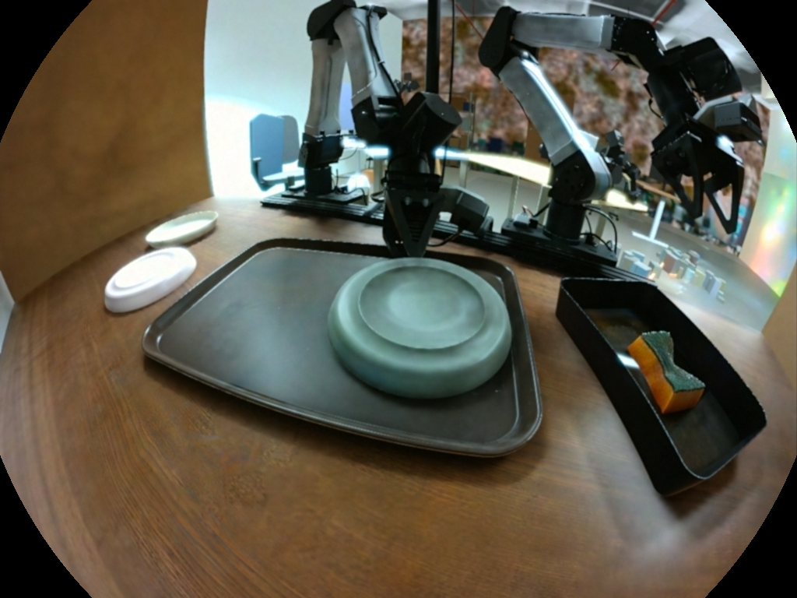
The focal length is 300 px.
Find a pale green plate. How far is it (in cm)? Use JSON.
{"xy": [453, 342], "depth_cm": 24.0}
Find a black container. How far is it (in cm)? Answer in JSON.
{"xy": [619, 305], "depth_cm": 32.8}
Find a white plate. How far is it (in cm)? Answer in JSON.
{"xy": [139, 282], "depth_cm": 32.3}
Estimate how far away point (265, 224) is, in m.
0.569
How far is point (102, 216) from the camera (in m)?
0.514
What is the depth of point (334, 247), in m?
0.441
